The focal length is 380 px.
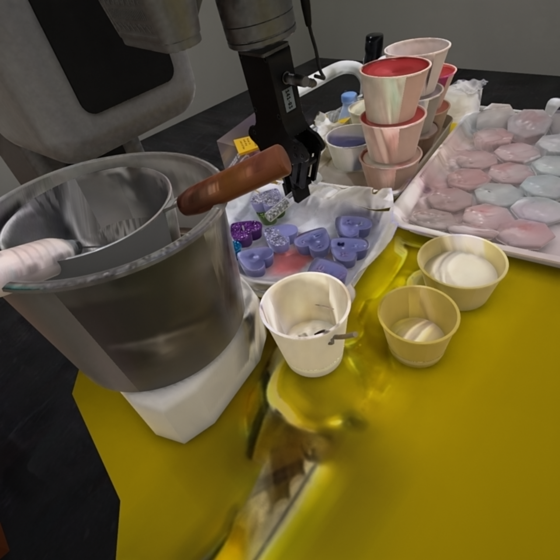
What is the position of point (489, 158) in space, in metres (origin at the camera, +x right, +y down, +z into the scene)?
(0.258, -0.149, 0.467)

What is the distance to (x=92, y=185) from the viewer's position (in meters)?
0.286

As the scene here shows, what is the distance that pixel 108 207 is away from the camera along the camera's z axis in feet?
0.974

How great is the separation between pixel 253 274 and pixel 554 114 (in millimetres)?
433

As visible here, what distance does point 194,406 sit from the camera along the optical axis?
257mm

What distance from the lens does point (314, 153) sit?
1.150ft

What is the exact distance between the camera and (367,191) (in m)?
0.417

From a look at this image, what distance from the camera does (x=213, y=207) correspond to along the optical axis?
0.216 metres

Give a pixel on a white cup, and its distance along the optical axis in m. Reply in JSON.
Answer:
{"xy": [290, 311], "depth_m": 0.310}

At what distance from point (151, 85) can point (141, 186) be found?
20.3cm

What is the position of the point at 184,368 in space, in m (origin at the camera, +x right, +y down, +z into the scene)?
(-0.061, 0.056, 0.243)

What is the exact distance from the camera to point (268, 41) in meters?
0.282

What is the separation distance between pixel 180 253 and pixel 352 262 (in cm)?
19.9

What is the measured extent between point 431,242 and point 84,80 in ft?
1.191

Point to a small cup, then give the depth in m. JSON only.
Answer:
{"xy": [408, 313], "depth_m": 0.306}

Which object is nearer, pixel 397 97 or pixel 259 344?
pixel 259 344

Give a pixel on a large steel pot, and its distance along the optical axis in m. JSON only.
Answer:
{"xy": [118, 342], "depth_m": 0.210}

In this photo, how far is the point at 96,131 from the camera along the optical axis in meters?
0.397

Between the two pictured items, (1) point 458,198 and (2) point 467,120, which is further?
(2) point 467,120

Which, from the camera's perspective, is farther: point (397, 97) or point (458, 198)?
point (458, 198)

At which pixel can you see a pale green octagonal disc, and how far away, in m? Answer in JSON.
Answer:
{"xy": [499, 191], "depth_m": 0.416}
